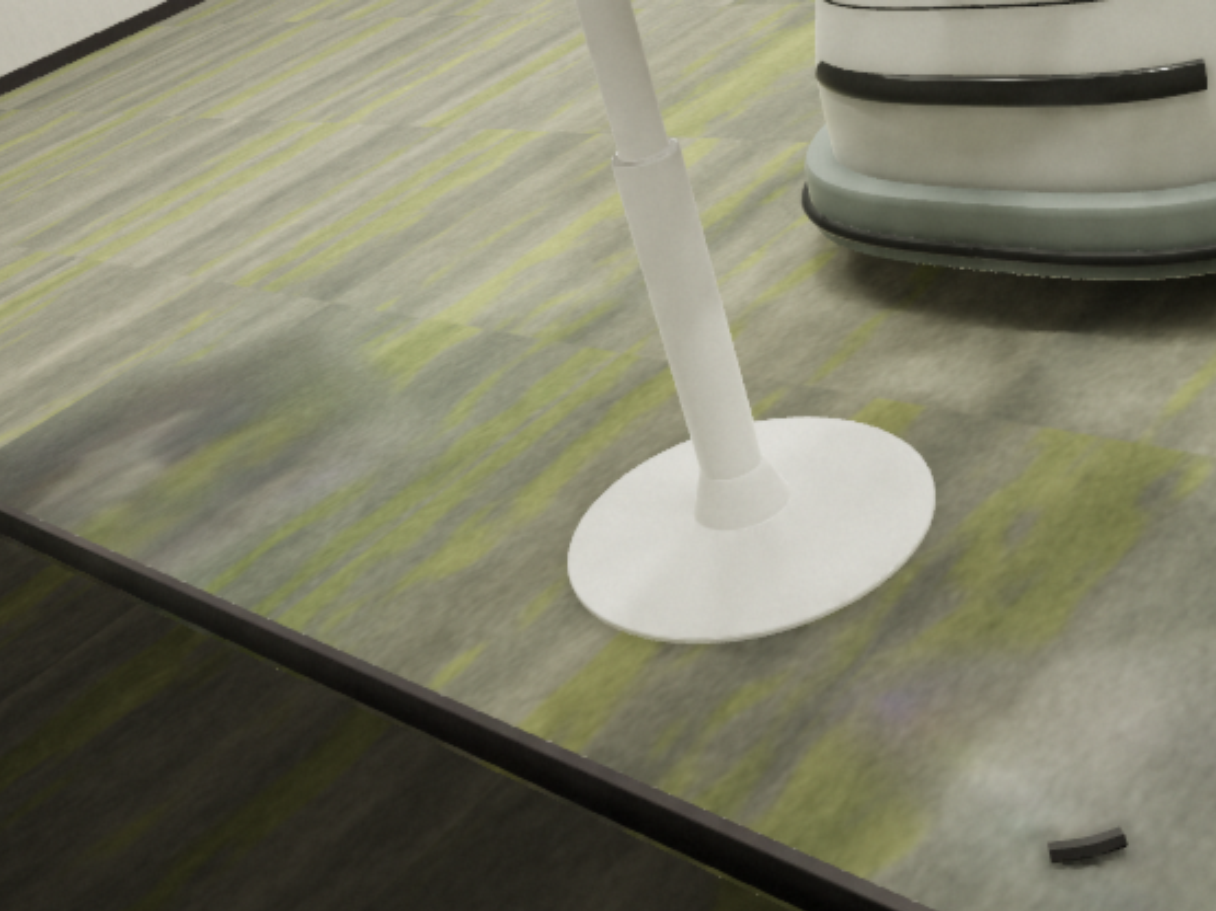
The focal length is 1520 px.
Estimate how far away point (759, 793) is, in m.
0.96
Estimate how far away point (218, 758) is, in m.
1.15
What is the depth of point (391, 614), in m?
1.25
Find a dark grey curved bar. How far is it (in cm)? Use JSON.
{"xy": [1111, 844], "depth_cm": 84.4}
